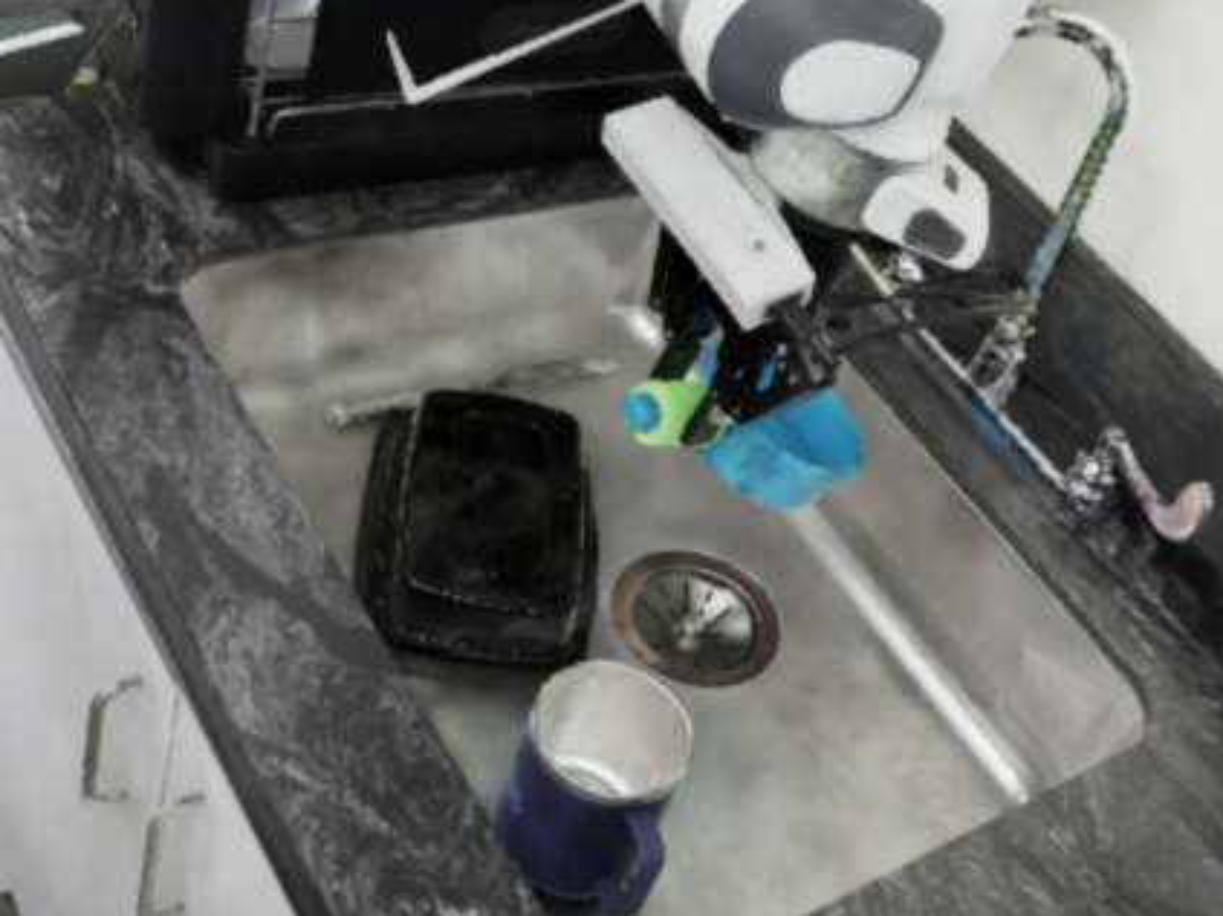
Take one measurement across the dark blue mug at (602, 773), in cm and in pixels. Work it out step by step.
Actual size ≈ 12.7 cm
Edge pixels: (556, 895), (642, 670)
Size in the image = sqrt((642 - 556)^2 + (895 - 670)^2) = 241 px
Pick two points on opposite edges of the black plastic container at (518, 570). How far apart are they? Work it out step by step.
Actual size ≈ 15.6 cm
Edge pixels: (358, 524), (598, 554)
Size in the image = sqrt((598 - 358)^2 + (554 - 524)^2) = 242 px
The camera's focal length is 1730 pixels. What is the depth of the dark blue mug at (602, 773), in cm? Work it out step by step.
Distance = focal length * actual size / size in the image = 1730 * 12.7 / 241 = 91.2 cm
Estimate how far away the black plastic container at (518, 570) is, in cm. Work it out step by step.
Distance = focal length * actual size / size in the image = 1730 * 15.6 / 242 = 111.5 cm
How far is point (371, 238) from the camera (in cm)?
112.0
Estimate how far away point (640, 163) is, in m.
0.823
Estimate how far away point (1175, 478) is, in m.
1.131
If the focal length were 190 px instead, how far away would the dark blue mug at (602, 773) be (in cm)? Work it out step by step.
Distance = focal length * actual size / size in the image = 190 * 12.7 / 241 = 10.0 cm
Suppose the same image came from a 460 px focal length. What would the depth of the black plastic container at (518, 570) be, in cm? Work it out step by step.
Distance = focal length * actual size / size in the image = 460 * 15.6 / 242 = 29.7 cm
